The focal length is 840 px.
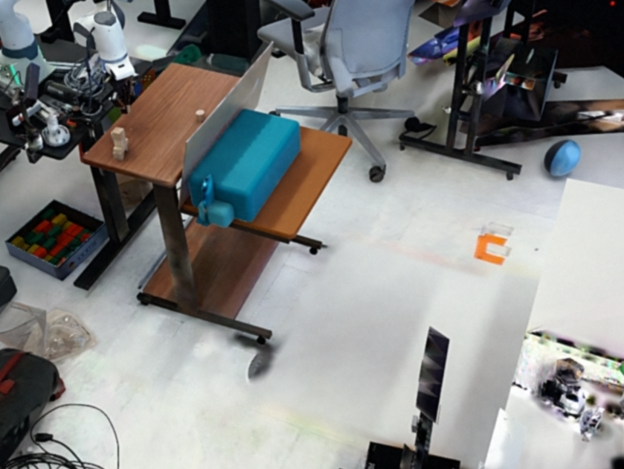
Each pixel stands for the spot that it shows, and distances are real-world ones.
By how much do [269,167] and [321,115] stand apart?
125.0 centimetres

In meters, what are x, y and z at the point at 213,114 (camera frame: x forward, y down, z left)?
(2.627, -0.377, 0.308)

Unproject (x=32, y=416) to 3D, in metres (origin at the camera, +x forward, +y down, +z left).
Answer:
(2.781, 0.609, 0.937)

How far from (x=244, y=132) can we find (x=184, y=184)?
0.931ft

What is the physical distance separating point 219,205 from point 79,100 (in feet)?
2.355

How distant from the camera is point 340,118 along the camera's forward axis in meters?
3.805

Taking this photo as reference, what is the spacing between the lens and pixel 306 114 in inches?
153.89

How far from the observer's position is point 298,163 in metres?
2.885

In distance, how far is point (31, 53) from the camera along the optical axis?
2.905m

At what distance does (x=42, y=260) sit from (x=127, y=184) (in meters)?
0.497

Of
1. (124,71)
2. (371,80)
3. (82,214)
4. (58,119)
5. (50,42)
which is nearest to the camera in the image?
(124,71)

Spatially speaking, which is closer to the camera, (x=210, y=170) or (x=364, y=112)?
(x=210, y=170)

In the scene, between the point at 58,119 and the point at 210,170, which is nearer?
the point at 210,170

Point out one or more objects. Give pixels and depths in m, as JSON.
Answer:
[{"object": "teal container", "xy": [230, 168], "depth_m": 2.665}, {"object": "grey chair", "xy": [375, 30], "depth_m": 3.273}]

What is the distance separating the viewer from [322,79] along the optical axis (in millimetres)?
3497

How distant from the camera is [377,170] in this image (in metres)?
3.690

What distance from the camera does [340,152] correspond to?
2922 millimetres

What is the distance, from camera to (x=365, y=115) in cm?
385.6
